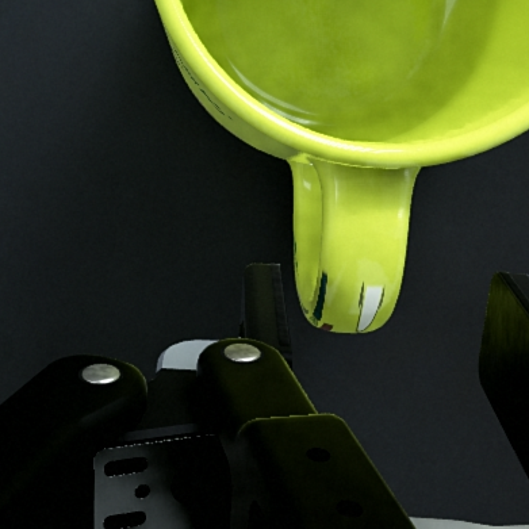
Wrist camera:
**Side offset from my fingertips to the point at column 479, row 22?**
Right: 0.035 metres.

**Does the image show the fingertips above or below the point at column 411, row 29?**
Below.

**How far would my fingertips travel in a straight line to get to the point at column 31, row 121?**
0.122 metres.

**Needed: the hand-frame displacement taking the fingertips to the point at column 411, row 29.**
Right: 0.019 metres, up: 0.039 metres, forward: 0.090 metres.

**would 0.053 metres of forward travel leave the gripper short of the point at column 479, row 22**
Yes.

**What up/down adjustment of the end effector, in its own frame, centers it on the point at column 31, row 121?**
Up: 0.014 metres.

